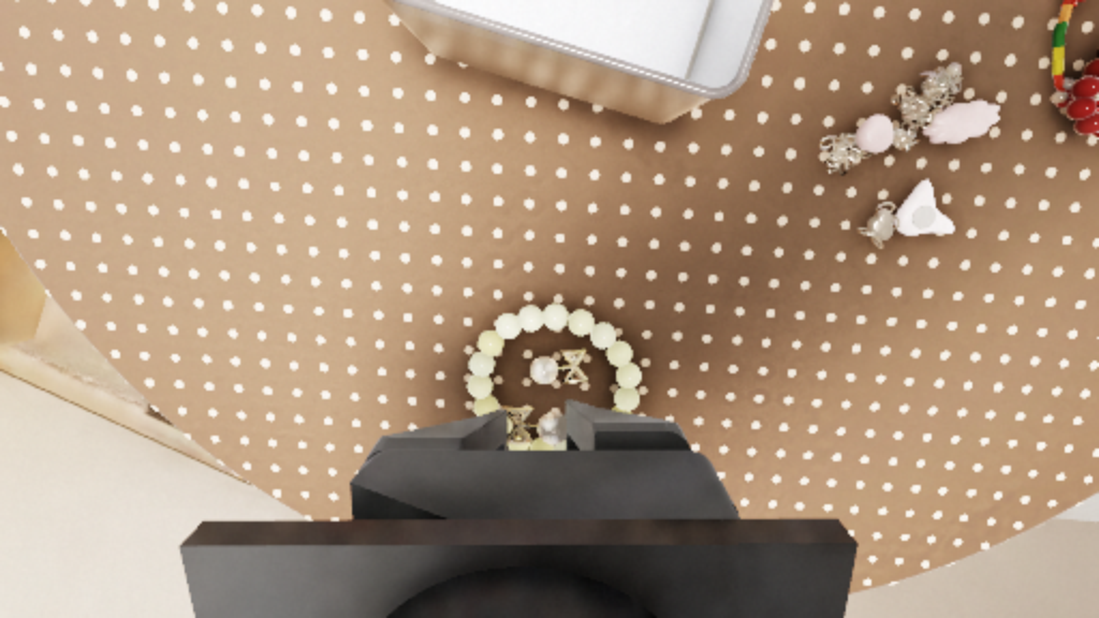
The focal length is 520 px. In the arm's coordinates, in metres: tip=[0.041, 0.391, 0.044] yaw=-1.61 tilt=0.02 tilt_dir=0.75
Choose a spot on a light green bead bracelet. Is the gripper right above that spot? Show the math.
Light green bead bracelet: pixel (578, 327)
Where the gripper would land: (540, 384)
Gap right in the picture ≈ 0.015 m
Gap up in the picture ≈ 0.029 m
Picture right, in the arm's axes = (cos(yaw), sin(yaw)) = (cos(-1.61), sin(-1.61)) = (-0.039, -0.999)
Picture up, in the arm's axes = (-sin(yaw), cos(yaw)) = (0.999, -0.039)
Move = gap right × picture right + gap up × picture up = 0.015 × (-0.039, -0.999) + 0.029 × (0.999, -0.039) = (0.028, -0.016) m
Goal = tip + move = (0.041, 0.391) + (0.028, -0.016) = (0.069, 0.375) m
Distance to move = √(0.028² + (-0.016)²) = 0.032 m
Lined up (within 0.02 m)? 0.032 ≥ 0.02, so no
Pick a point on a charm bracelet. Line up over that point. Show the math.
Charm bracelet: pixel (960, 125)
Where the gripper would land: (540, 384)
Gap right in the picture ≈ 0.150 m
Gap up in the picture ≈ 0.103 m
Picture right, in the arm's axes = (cos(yaw), sin(yaw)) = (cos(-1.61), sin(-1.61)) = (-0.039, -0.999)
Picture up, in the arm's axes = (-sin(yaw), cos(yaw)) = (0.999, -0.039)
Move = gap right × picture right + gap up × picture up = 0.150 × (-0.039, -0.999) + 0.103 × (0.999, -0.039) = (0.097, -0.154) m
Goal = tip + move = (0.041, 0.391) + (0.097, -0.154) = (0.138, 0.237) m
Distance to move = √(0.097² + (-0.154)²) = 0.182 m
Lined up before the move (within 0.02 m)? 0.182 ≥ 0.02, so no
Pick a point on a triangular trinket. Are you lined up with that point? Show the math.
Triangular trinket: pixel (930, 219)
Where the gripper would land: (540, 384)
Gap right in the picture ≈ 0.145 m
Gap up in the picture ≈ 0.070 m
Picture right, in the arm's axes = (cos(yaw), sin(yaw)) = (cos(-1.61), sin(-1.61)) = (-0.039, -0.999)
Picture up, in the arm's axes = (-sin(yaw), cos(yaw)) = (0.999, -0.039)
Move = gap right × picture right + gap up × picture up = 0.145 × (-0.039, -0.999) + 0.070 × (0.999, -0.039) = (0.064, -0.148) m
Goal = tip + move = (0.041, 0.391) + (0.064, -0.148) = (0.105, 0.243) m
Distance to move = √(0.064² + (-0.148)²) = 0.161 m
Lined up (within 0.02 m)? 0.161 ≥ 0.02, so no
